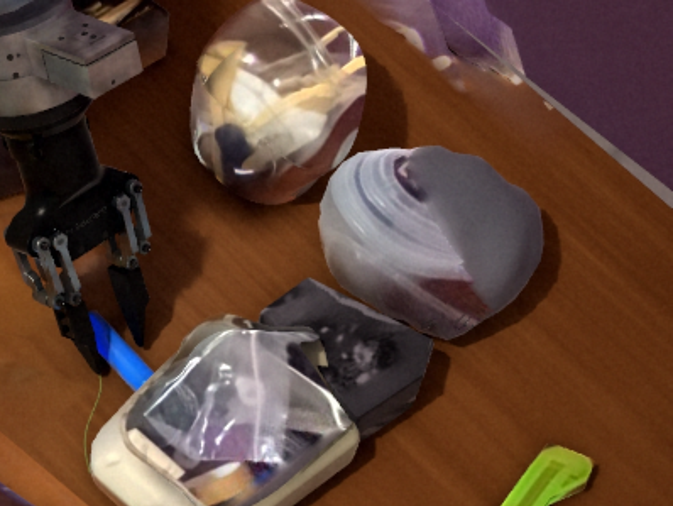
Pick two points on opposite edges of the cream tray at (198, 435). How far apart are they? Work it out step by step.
Real span ≈ 12.8 cm
Edge pixels: (189, 331), (325, 480)
Apparent span = √((325 - 189)² + (480 - 331)²) = 202 px
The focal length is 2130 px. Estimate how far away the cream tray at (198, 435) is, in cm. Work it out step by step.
Depth = focal length × real span / apparent span = 2130 × 12.8 / 202 = 135.0 cm
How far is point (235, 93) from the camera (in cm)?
148.9
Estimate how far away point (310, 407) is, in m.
1.342
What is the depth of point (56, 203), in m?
1.314
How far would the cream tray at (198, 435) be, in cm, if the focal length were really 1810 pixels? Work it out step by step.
Depth = focal length × real span / apparent span = 1810 × 12.8 / 202 = 114.7 cm
